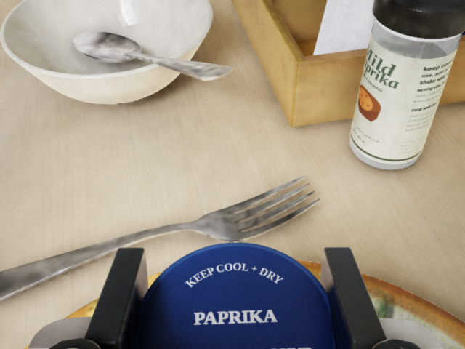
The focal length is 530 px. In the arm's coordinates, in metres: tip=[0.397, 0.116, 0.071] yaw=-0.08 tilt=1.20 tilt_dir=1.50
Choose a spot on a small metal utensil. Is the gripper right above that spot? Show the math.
Small metal utensil: at (225, 225)
Going straight down, the gripper lands: below the picture
Gap right in the picture: about -0.005 m
Gap up in the picture: about 0.105 m
Picture right, in the arm's axes = (cos(yaw), sin(yaw)) = (cos(-0.08), sin(-0.08)) = (0.997, -0.080)
Picture up, in the arm's axes = (-sin(yaw), cos(yaw)) = (0.080, 0.997)
Move = gap right * picture right + gap up * picture up = -0.005 * (0.997, -0.080) + 0.105 * (0.080, 0.997) = (0.003, 0.105) m
Goal = tip + move = (0.397, 0.116) + (0.003, 0.105) = (0.400, 0.221) m
Distance to move = sqrt(0.003^2 + 0.105^2) = 0.105 m
Lined up (within 0.02 m)? 0.105 >= 0.02, so no
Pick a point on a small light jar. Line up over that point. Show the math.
Small light jar: at (383, 121)
Going straight down, the gripper lands: below the picture
Gap right in the picture: about 0.085 m
Gap up in the picture: about 0.153 m
Picture right, in the arm's axes = (cos(yaw), sin(yaw)) = (cos(-0.08), sin(-0.08)) = (0.997, -0.080)
Picture up, in the arm's axes = (-sin(yaw), cos(yaw)) = (0.080, 0.997)
Move = gap right * picture right + gap up * picture up = 0.085 * (0.997, -0.080) + 0.153 * (0.080, 0.997) = (0.097, 0.146) m
Goal = tip + move = (0.397, 0.116) + (0.097, 0.146) = (0.494, 0.262) m
Distance to move = sqrt(0.097^2 + 0.146^2) = 0.175 m
Lined up before moving (within 0.02 m)? 0.175 >= 0.02, so no
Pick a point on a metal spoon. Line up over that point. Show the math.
Metal spoon: at (119, 47)
Going straight down, the gripper lands: below the picture
Gap right in the picture: about -0.088 m
Gap up in the picture: about 0.265 m
Picture right, in the arm's axes = (cos(yaw), sin(yaw)) = (cos(-0.08), sin(-0.08)) = (0.997, -0.080)
Picture up, in the arm's axes = (-sin(yaw), cos(yaw)) = (0.080, 0.997)
Move = gap right * picture right + gap up * picture up = -0.088 * (0.997, -0.080) + 0.265 * (0.080, 0.997) = (-0.067, 0.271) m
Goal = tip + move = (0.397, 0.116) + (-0.067, 0.271) = (0.330, 0.387) m
Distance to move = sqrt((-0.067)^2 + 0.271^2) = 0.279 m
Lined up before moving (within 0.02 m)? 0.279 >= 0.02, so no
